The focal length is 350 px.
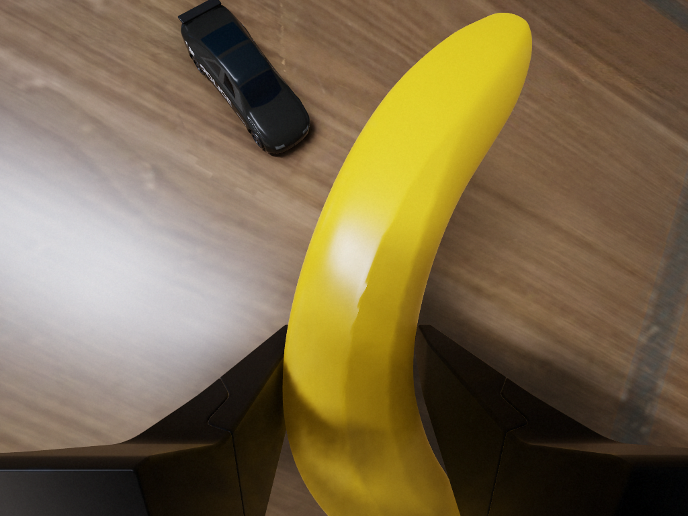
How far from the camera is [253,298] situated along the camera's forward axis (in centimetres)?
17.1

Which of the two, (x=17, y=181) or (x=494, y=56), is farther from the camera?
(x=17, y=181)

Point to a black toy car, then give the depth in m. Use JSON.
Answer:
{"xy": [226, 68], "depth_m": 0.160}

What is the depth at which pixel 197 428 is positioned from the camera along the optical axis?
2.40 inches

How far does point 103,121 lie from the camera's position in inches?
6.54

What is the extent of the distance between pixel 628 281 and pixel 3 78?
0.345 meters

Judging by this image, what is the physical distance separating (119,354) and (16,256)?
61 mm

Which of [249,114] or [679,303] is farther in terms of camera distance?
[679,303]

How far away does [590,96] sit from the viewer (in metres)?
0.226

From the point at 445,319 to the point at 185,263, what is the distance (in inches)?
5.28

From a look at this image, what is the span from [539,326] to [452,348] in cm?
13.6

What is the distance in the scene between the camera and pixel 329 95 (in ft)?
0.625

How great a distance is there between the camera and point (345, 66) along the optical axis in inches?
7.64

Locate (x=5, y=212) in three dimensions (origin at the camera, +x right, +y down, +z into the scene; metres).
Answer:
(-0.147, -0.020, 0.154)

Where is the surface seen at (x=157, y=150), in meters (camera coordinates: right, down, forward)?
(-0.089, -0.051, 0.170)

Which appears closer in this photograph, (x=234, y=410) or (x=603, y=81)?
(x=234, y=410)

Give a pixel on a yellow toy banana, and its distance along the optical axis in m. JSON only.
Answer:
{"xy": [385, 181], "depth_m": 0.085}

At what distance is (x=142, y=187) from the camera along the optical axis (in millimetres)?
166

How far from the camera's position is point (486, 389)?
2.88 inches
